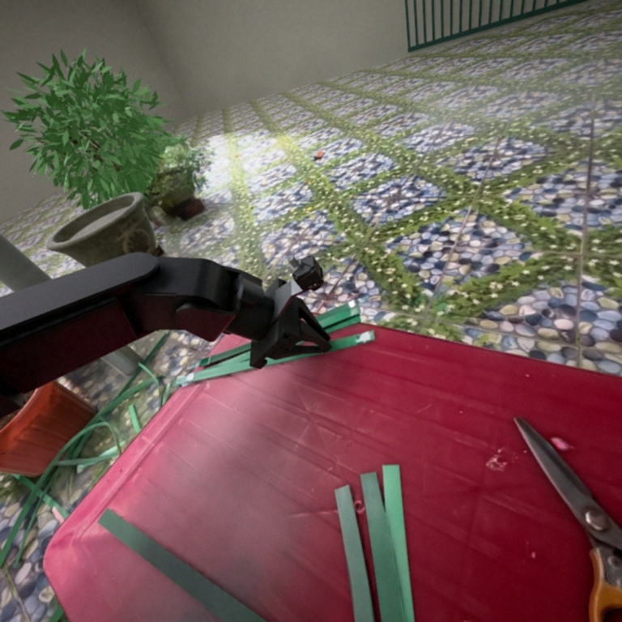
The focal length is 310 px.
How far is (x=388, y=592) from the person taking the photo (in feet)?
0.775

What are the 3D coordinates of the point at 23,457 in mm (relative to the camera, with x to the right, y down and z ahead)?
(-902, 462, 966)

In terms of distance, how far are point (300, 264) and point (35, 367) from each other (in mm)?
252

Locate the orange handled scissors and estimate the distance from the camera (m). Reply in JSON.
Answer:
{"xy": [606, 595], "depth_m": 0.199}

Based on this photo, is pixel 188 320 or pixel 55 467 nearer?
pixel 188 320

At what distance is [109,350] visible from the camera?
0.309 meters

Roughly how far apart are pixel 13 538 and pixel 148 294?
1178mm

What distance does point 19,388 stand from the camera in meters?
0.268

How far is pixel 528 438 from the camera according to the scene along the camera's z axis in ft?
0.902

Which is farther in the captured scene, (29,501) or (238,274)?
(29,501)

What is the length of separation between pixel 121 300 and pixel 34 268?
0.979 metres

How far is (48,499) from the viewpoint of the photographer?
3.212 ft

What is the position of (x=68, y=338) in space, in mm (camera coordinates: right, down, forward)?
(-214, 25, 271)

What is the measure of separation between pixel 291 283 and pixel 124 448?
1.010 meters

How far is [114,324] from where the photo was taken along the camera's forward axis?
295 mm

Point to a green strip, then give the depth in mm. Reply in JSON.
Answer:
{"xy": [189, 377], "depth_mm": 461}

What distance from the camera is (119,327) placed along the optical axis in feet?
0.986

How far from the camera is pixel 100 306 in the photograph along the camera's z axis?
10.83 inches

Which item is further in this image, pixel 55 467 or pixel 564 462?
pixel 55 467
